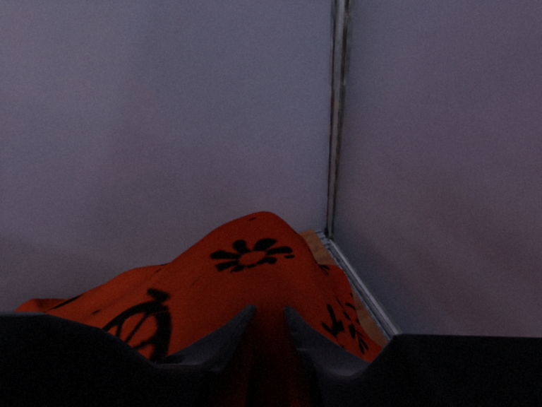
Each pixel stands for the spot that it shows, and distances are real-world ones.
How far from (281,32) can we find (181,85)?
0.690 ft

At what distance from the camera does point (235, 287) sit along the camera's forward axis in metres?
0.136

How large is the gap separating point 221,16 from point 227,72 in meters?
0.076

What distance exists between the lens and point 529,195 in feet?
0.631

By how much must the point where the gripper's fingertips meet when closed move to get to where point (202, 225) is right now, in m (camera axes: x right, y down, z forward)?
(-0.199, 0.007, 0.441)

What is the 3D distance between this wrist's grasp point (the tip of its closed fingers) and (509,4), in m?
0.326

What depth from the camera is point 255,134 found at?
44.2 cm

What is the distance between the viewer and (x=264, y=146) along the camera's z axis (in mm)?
464

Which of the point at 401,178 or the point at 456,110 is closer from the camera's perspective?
the point at 456,110

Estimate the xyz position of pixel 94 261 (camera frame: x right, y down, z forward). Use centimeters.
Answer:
(-49.1, 16.2, 52.5)

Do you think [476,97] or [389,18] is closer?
[476,97]

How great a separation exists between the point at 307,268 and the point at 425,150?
260 mm

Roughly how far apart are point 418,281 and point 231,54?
55.9cm

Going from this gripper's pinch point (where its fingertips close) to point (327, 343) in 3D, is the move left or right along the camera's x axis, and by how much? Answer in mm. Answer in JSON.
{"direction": "right", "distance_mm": 20}

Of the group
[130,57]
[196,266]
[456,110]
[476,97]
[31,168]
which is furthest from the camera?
[31,168]

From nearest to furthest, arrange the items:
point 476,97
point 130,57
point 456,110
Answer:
point 476,97, point 456,110, point 130,57

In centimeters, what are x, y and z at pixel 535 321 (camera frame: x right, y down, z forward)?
(30.3, 13.6, 21.7)

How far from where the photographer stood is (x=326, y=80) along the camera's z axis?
413 mm

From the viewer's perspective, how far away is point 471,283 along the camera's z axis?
27.3 cm

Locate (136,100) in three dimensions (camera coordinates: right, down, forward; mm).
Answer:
(-249, -190, 350)

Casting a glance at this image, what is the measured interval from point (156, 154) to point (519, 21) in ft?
1.744

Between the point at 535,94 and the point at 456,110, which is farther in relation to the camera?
the point at 456,110

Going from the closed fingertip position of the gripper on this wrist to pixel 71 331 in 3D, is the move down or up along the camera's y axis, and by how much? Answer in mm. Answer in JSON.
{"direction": "up", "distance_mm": 48}

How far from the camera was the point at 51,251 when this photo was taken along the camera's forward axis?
18.73 inches

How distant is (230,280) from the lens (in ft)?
0.467

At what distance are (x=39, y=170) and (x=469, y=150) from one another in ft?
2.339

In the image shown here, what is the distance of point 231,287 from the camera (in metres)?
0.136
